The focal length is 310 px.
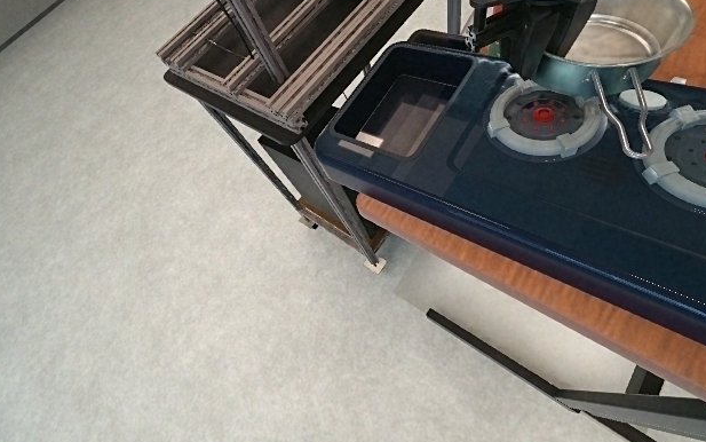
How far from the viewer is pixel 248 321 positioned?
3.468 ft

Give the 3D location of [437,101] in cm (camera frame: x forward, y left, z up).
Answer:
(34.5, -9.3, 13.1)

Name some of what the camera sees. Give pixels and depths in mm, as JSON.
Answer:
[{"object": "silver saucepan", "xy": [632, 46], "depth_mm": 226}]

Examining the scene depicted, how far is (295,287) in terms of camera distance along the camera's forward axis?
1.065 meters

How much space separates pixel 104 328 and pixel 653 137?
5.224ft

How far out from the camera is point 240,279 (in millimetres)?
1137

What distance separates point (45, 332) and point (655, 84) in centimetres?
188.7

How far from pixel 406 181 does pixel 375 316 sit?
755 mm

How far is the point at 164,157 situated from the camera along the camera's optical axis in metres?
1.574

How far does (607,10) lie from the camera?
0.237m

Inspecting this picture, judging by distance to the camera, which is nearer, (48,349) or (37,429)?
(37,429)

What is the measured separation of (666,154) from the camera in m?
0.222

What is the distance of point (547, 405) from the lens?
0.750m

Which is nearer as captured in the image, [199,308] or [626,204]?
[626,204]

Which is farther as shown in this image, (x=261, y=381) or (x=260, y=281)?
(x=260, y=281)

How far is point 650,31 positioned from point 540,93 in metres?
0.074

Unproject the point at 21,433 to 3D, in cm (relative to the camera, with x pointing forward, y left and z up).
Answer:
(110.1, 115.5, -73.9)

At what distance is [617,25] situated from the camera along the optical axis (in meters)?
0.237
